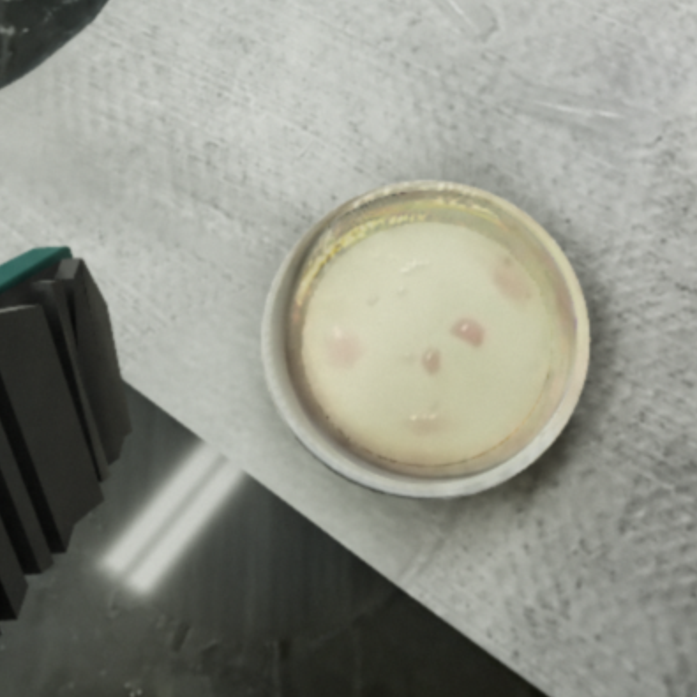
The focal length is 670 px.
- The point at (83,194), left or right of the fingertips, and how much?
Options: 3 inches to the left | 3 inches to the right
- 3 inches to the left
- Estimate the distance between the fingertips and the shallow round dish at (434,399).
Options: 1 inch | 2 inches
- 2 inches
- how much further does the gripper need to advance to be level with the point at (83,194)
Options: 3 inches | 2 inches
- 3 inches
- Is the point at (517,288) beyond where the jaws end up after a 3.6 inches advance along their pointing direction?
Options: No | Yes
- No
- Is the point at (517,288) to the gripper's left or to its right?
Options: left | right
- right
